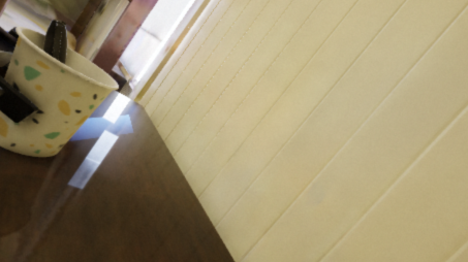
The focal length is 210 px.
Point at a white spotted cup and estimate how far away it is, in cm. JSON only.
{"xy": [62, 110], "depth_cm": 21.1}
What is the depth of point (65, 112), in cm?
21.4
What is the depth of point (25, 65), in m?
0.186
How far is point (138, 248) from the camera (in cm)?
22.0
